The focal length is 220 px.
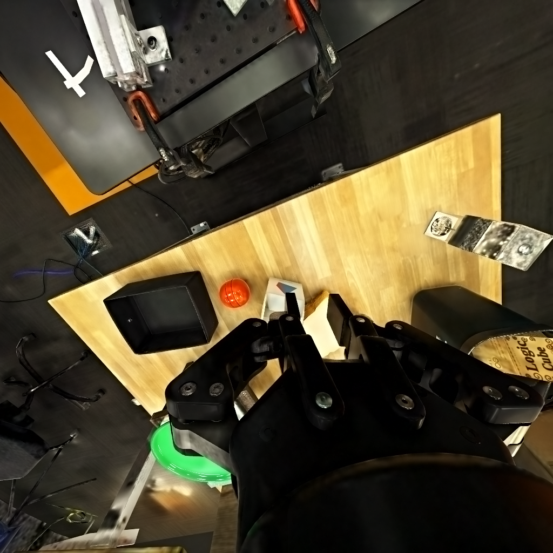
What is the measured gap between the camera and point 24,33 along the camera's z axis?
1.005ft

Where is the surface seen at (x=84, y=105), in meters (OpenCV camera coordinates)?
(-0.297, -0.264, 0.337)

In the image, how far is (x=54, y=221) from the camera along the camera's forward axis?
1136 mm

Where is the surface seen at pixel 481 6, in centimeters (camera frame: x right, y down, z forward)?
(74.4, -98.1, 79.2)

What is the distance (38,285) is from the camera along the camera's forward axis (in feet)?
4.219

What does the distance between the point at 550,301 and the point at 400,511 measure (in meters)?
1.969

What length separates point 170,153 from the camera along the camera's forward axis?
329mm

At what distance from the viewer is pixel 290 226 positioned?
0.405 meters

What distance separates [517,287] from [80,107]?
189.5cm

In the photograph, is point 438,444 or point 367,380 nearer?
point 438,444

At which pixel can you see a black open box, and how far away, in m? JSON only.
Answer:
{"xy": [150, 318], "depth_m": 0.484}

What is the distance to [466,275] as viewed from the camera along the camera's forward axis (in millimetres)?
434

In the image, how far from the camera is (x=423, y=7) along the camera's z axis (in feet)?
2.615

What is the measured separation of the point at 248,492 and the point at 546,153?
162.1 cm

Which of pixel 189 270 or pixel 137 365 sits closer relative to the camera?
pixel 189 270

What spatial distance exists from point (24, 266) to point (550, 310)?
3.038 metres

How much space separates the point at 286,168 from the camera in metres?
1.013

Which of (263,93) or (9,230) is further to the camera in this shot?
(9,230)
